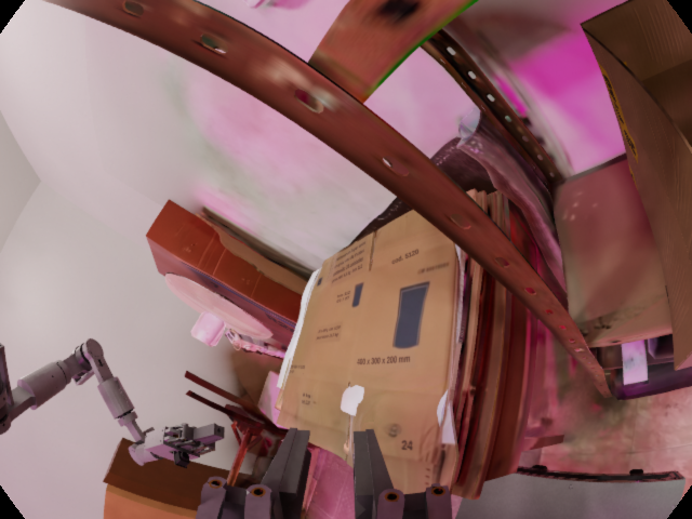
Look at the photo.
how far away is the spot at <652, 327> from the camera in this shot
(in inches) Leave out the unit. 7.6
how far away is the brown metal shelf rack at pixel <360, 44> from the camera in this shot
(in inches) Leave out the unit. 3.3
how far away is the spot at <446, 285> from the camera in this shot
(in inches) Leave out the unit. 15.9
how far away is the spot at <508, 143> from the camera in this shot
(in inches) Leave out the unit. 14.4
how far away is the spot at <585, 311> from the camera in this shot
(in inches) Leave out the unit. 11.4
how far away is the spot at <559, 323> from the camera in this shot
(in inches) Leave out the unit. 9.2
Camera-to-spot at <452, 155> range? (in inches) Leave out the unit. 19.4
